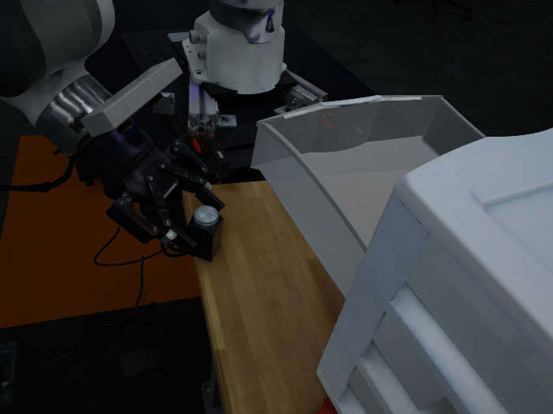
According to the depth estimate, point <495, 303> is 22 centimetres from the camera.
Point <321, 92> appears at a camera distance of 83 centimetres.
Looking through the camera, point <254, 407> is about 45 centimetres away.
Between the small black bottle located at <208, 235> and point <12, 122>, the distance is 171 centimetres.
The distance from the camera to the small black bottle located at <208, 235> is 54 centimetres.
